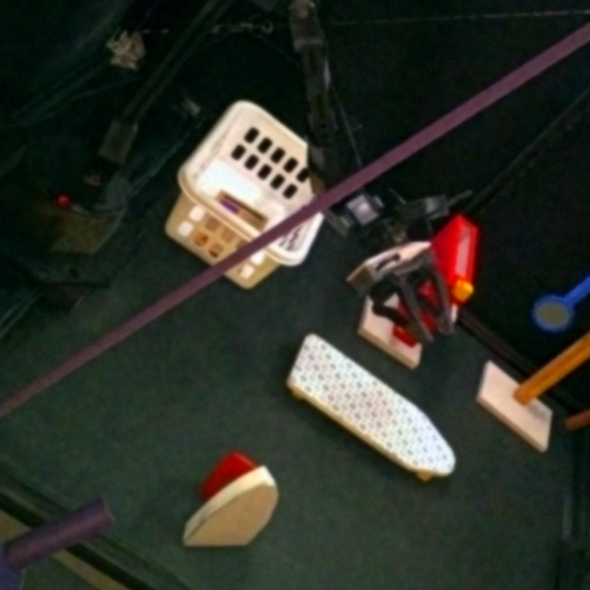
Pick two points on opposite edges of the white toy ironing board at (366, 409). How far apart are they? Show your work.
True size ≈ 27.9 cm
Endpoints: (295, 358), (451, 470)
Size in the image = √((451 − 295)² + (470 − 358)²) = 192 px
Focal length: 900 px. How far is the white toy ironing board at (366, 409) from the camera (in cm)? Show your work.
Depth = focal length × true size ÷ size in the image = 900 × 27.9 ÷ 192 = 130.8 cm
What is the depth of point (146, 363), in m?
1.097
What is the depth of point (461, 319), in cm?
158.3
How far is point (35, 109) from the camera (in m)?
1.211
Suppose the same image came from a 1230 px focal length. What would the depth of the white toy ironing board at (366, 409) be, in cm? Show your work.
Depth = focal length × true size ÷ size in the image = 1230 × 27.9 ÷ 192 = 178.7 cm
